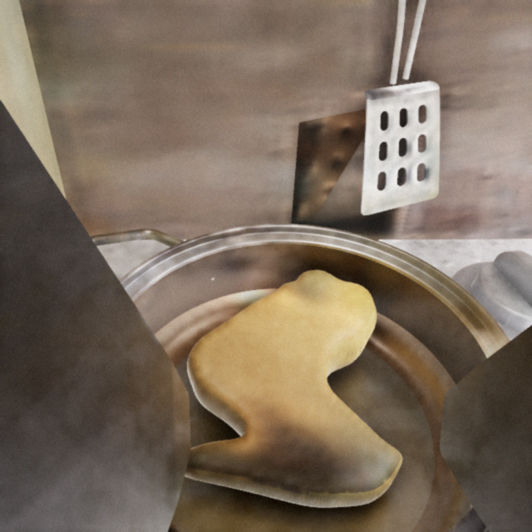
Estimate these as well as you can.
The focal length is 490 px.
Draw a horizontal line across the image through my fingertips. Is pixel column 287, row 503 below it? yes
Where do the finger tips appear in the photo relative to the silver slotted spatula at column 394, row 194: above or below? below
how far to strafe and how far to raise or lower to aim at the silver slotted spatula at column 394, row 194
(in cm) right: 3.9 cm, up: 3.3 cm
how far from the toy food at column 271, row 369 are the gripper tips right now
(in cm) 2.9 cm
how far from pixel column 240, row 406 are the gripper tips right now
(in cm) 2.6 cm
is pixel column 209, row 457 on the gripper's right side no
